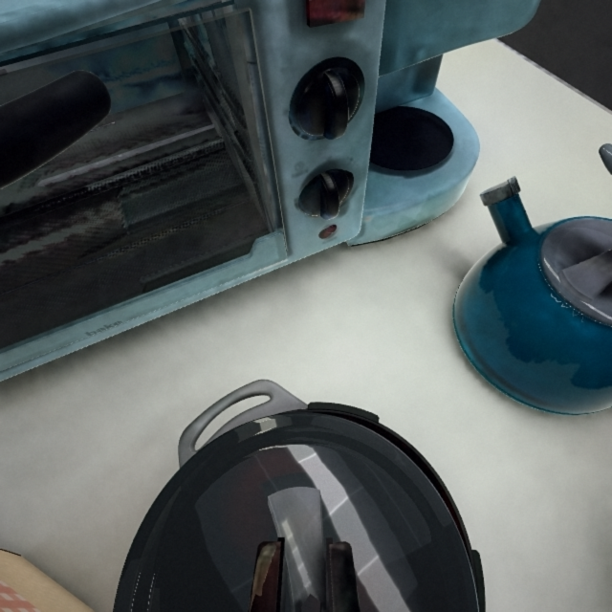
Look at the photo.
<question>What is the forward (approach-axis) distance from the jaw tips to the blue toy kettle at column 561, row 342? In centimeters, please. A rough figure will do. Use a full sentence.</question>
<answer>Moving straight along its axis, the tool tip reaches the level of the blue toy kettle at column 561, row 342 after 11 cm.</answer>
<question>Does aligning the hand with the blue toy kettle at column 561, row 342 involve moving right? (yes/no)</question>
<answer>Yes.</answer>
